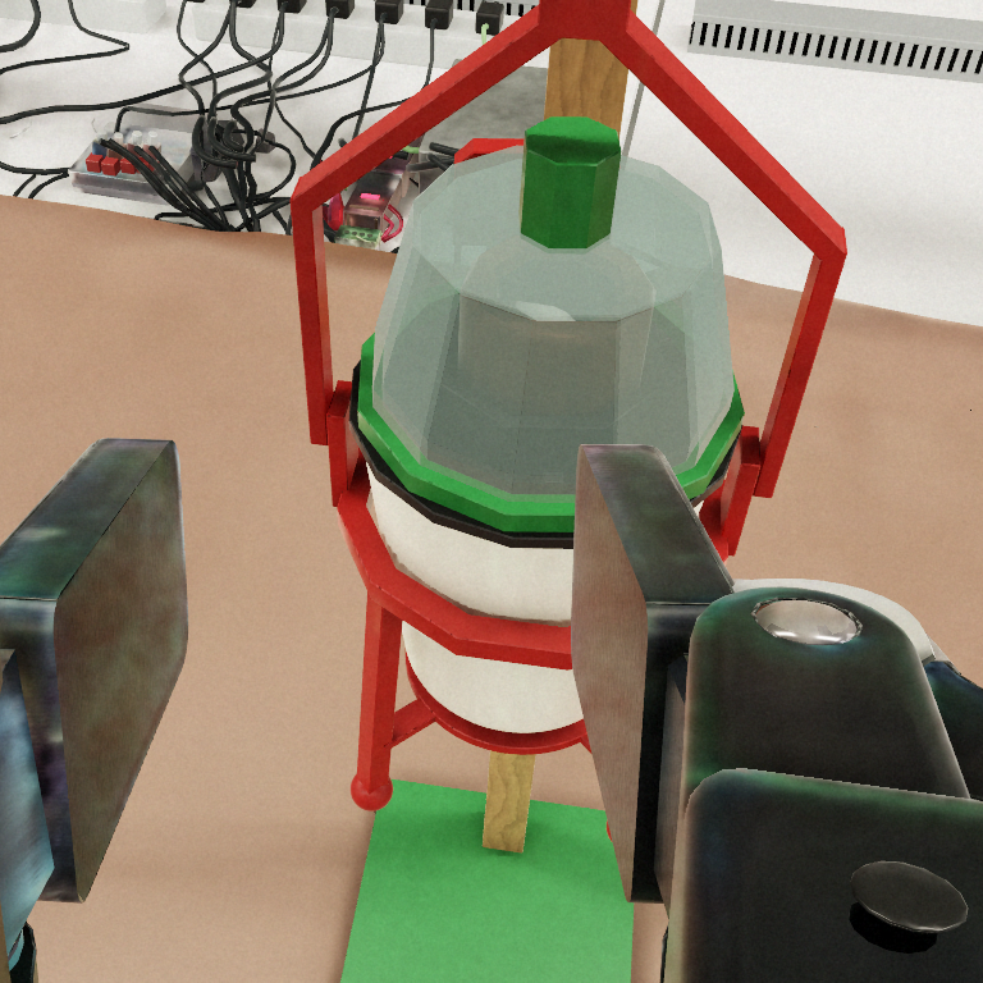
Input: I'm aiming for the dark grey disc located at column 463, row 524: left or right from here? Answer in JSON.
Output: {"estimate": "right"}
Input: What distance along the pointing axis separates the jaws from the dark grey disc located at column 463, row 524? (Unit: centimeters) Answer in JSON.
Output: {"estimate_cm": 10.5}
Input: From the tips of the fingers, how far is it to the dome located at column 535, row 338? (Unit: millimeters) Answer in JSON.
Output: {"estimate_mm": 98}
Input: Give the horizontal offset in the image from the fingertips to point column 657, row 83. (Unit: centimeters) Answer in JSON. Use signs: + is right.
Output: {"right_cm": 4.1}
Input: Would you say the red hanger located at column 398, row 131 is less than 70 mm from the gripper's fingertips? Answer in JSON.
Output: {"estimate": false}
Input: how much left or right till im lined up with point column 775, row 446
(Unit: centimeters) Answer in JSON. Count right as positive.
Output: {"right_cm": 7.4}
